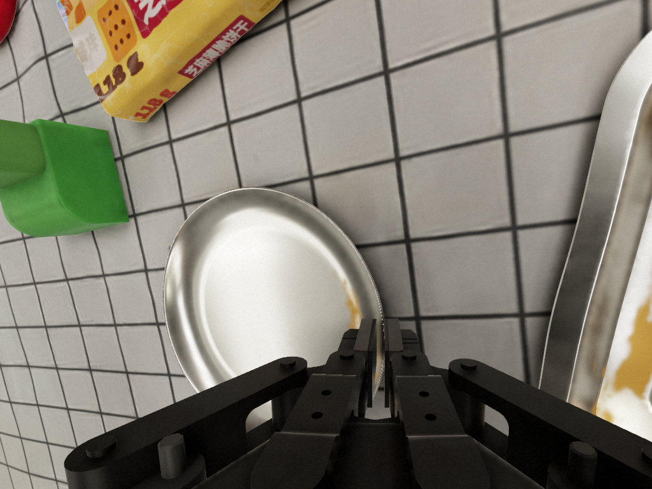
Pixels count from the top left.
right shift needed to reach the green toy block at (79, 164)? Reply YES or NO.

NO

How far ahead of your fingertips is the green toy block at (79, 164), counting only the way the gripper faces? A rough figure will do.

Roughly 0.07 m

